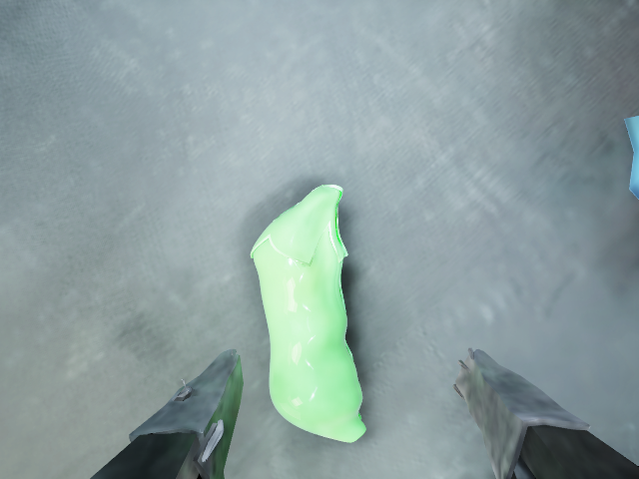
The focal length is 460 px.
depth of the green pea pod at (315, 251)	14 cm.
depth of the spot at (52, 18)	17 cm.
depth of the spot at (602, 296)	18 cm.
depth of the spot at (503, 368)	11 cm.
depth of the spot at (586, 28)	17 cm.
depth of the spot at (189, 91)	17 cm.
